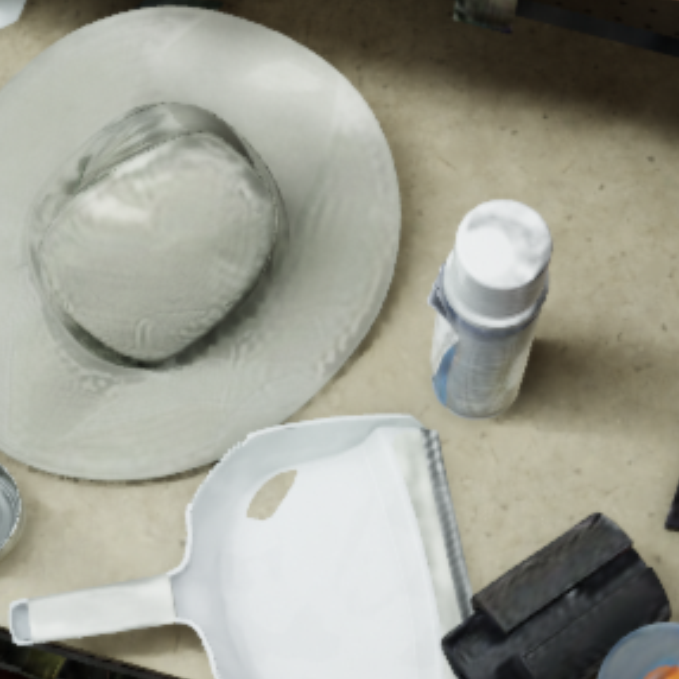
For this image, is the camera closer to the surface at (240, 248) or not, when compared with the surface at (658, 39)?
Yes
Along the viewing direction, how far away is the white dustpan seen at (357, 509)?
Looks like 1.33 m.
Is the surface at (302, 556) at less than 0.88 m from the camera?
No
